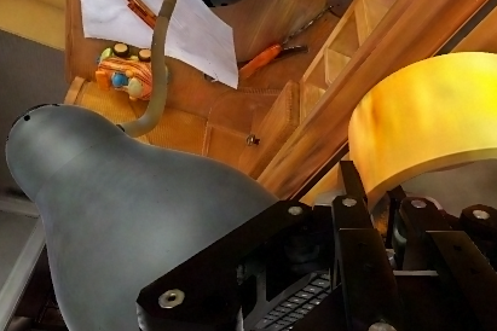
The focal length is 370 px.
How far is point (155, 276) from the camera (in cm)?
15.1
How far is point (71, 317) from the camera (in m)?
0.16
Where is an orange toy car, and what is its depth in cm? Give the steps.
Position in the image: (117, 63)
Edges: (123, 43), (123, 90)
Span in pixels = 90 - 43 = 47 px
Physical span ~ 8.6 cm
Distance from the camera = focal length * physical span / span in pixels = 370 * 8.6 / 47 = 67.7 cm
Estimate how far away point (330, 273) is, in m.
0.12
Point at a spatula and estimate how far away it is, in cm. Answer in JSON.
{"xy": [337, 4], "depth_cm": 58.0}
